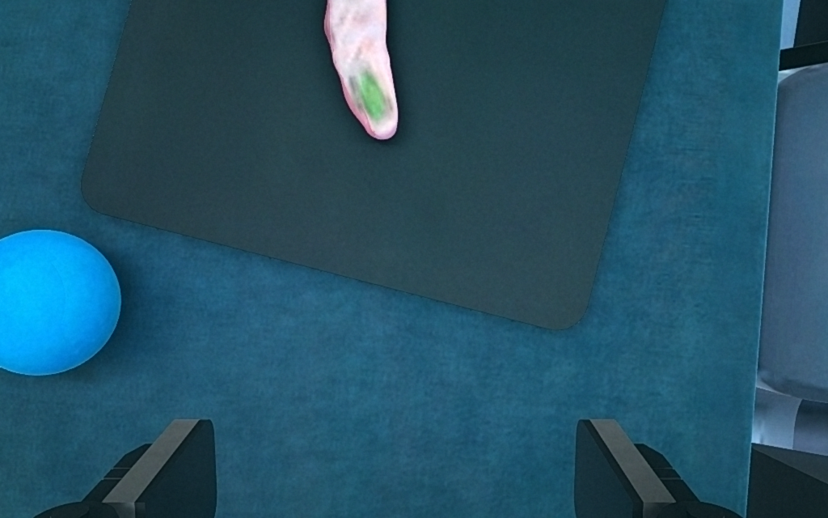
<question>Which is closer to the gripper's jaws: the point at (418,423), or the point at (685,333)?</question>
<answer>The point at (418,423).</answer>
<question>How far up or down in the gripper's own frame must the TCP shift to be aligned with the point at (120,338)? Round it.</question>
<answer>Move the gripper 1 inch down.</answer>
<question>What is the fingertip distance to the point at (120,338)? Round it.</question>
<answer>9 inches.</answer>
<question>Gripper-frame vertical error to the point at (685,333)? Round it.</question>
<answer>1 inch down.</answer>
